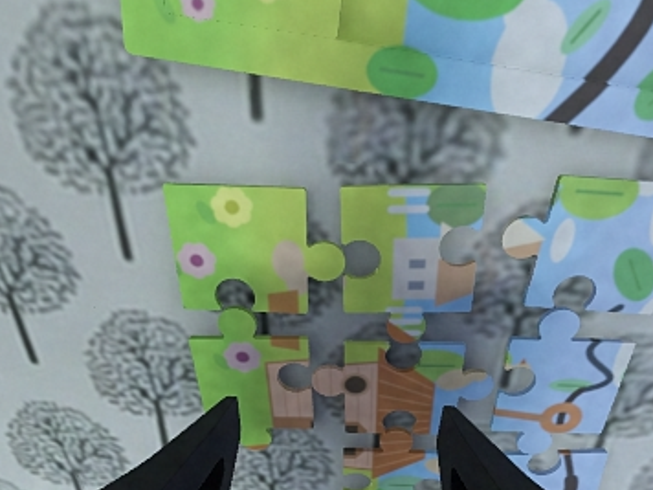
What distance is the point at (598, 395) from the camera at in cm? 13.8 cm.
If I'm looking through this camera, how far away is the point at (633, 252) in cm? 12.0 cm.
please estimate depth for the point at (428, 233)
Use cm. 12.3 cm.
what is distance of the point at (598, 81) to the camera
Use cm. 10.6 cm.
So how far away from us is the point at (299, 30) in this picture in cm? 10.6 cm.
Where along the depth axis is the point at (642, 312), counting from the camera in cm? 12.6 cm.
